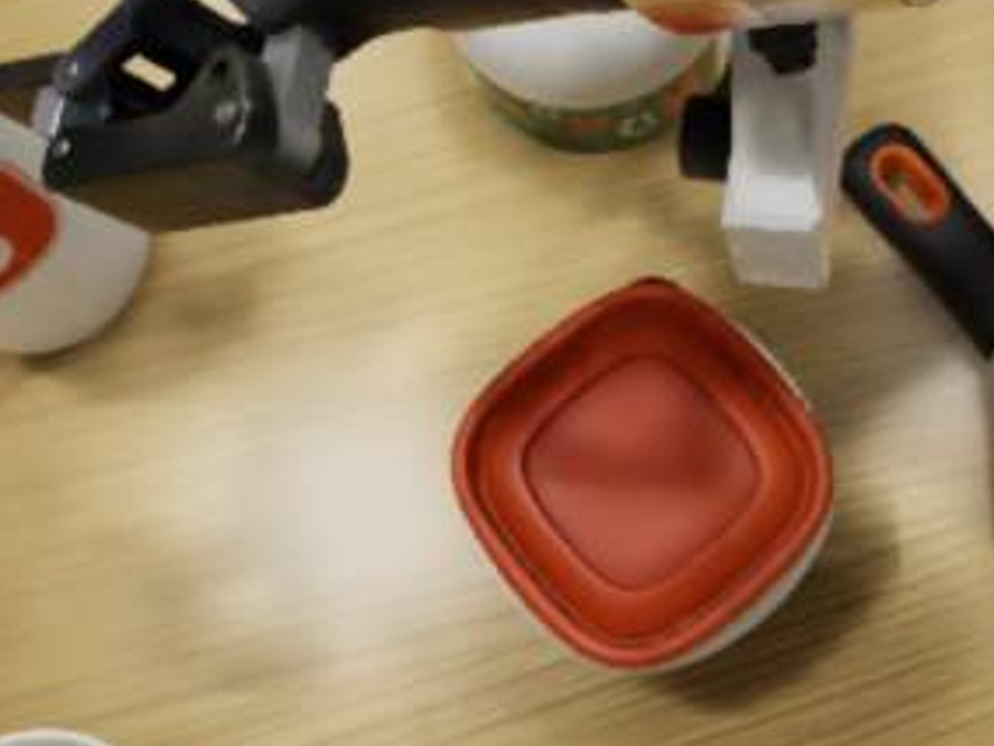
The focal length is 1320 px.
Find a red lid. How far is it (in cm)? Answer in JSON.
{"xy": [635, 565], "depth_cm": 43.0}
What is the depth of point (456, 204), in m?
0.556
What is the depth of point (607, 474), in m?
0.440
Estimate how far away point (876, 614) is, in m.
0.496
